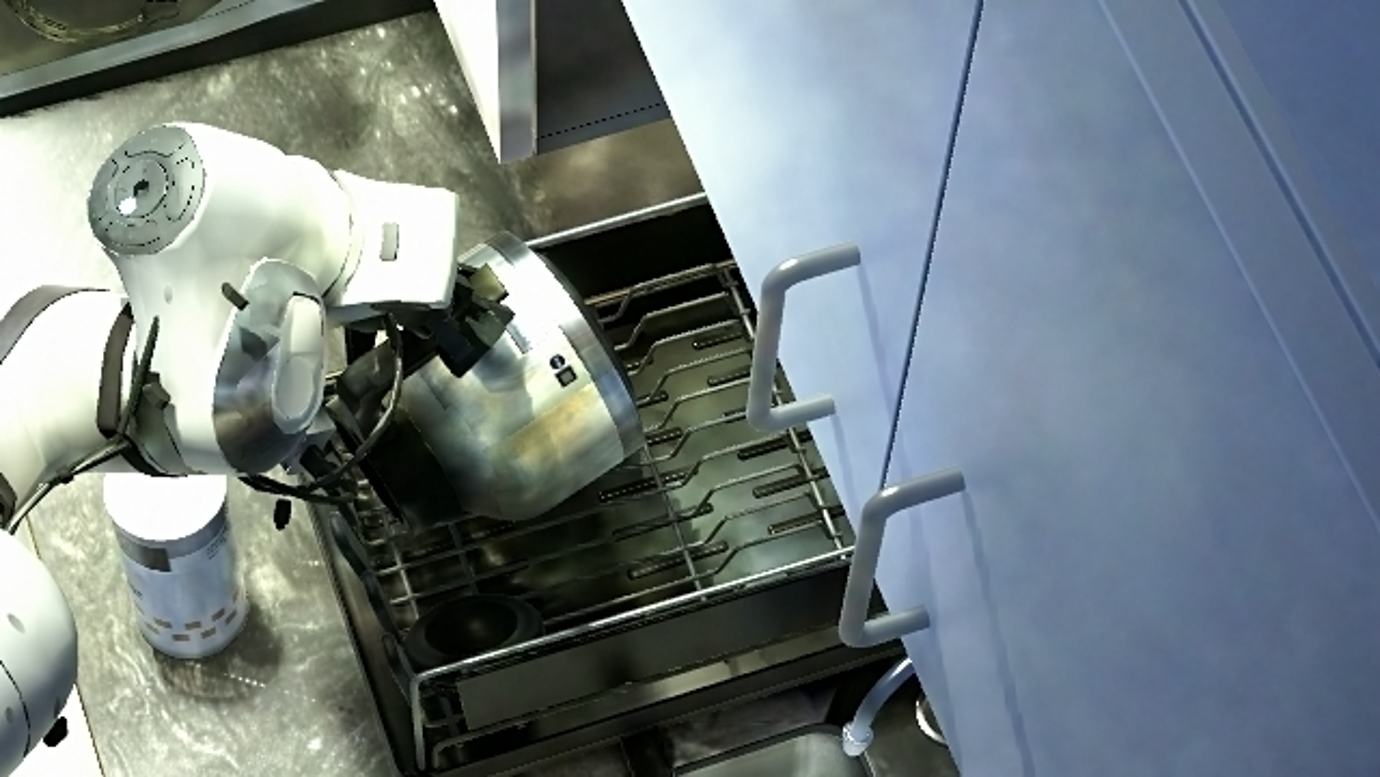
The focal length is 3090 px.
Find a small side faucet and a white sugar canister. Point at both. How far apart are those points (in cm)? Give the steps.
Small side faucet: pixel (852, 741), depth ≈ 192.6 cm
White sugar canister: pixel (190, 592), depth ≈ 197.0 cm
Gap across the image ≈ 42.9 cm
Depth gap = 197.0 - 192.6 = 4.4 cm
Straight-line distance = √(gap across the image² + depth gap²) = √(42.9² + 4.4²) = 43.1 cm
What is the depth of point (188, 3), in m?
2.305
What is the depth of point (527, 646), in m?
1.885
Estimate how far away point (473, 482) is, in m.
1.910
